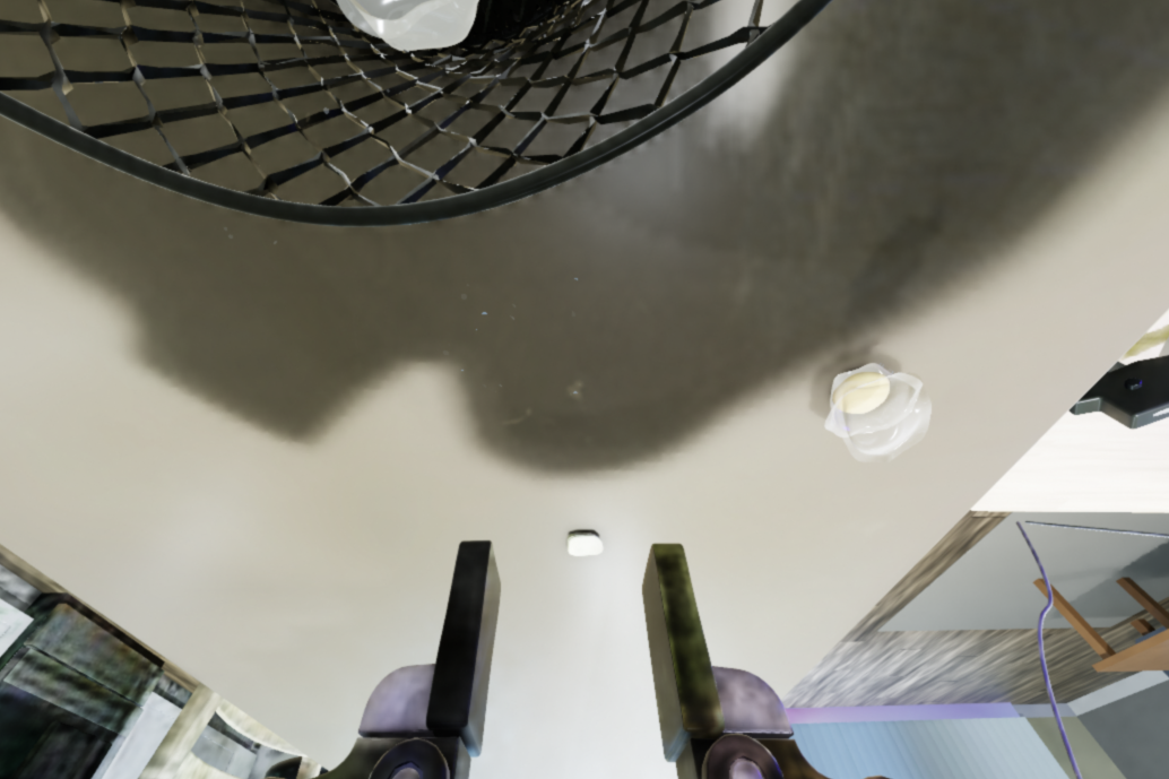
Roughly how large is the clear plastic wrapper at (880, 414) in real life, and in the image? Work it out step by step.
Real size: about 4.6 cm
Edges: (871, 461), (889, 368)
Size in the image = sqrt((889 - 871)^2 + (461 - 368)^2) = 95 px
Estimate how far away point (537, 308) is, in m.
0.187
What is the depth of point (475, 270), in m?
0.175
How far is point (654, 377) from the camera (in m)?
0.212
